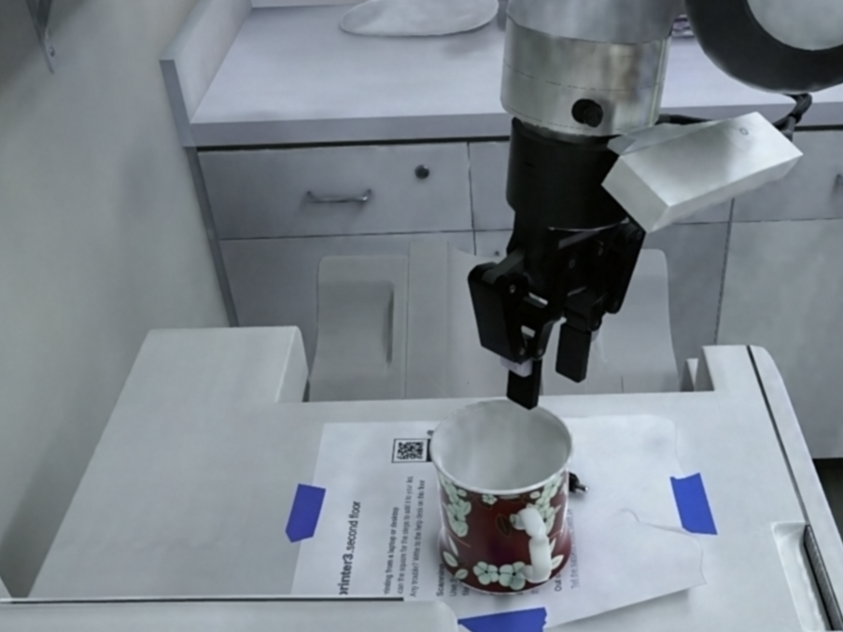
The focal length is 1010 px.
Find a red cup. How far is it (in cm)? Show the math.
Pixel: (484, 487)
Edge pixels: (502, 399), (502, 593)
Size in pixels = 593 − 399 = 194 px
Physical size ≈ 12.9 cm
Depth = focal length × physical size / size in pixels = 1010 × 12.9 / 194 = 67.2 cm
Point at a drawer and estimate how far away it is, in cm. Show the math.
Pixel: (375, 186)
Edge pixels: (208, 195), (469, 186)
Size in pixels = √((469 − 208)² + (195 − 186)²) = 261 px
Physical size ≈ 43.9 cm
Depth = focal length × physical size / size in pixels = 1010 × 43.9 / 261 = 169.9 cm
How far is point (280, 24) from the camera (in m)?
1.98
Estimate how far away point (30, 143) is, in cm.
112.2
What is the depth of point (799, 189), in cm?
172.9
